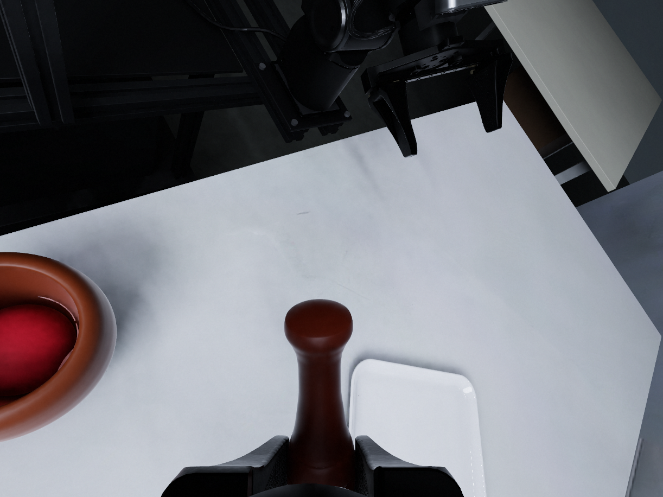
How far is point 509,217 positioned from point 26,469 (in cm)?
73.7

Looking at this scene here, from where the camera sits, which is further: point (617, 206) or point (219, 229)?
point (617, 206)

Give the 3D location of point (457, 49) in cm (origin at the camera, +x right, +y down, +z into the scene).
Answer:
(12.6, -19.9, 33.5)

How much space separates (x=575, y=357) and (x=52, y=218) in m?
1.08

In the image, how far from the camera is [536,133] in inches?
57.55

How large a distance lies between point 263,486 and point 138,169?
0.86m

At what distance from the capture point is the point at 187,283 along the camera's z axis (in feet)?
1.07

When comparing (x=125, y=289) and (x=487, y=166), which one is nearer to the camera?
(x=125, y=289)

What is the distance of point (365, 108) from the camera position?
1803mm

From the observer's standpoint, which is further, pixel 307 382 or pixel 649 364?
pixel 649 364

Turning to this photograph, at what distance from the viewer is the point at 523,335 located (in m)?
0.55

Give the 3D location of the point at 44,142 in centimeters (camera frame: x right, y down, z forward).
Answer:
(-50.0, -18.5, 59.0)

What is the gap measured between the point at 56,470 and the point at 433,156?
24.41 inches

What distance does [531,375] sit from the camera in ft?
1.73

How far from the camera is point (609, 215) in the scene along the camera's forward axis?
1356mm

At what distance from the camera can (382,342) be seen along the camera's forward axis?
41.3 cm

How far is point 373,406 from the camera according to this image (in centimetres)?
37.1
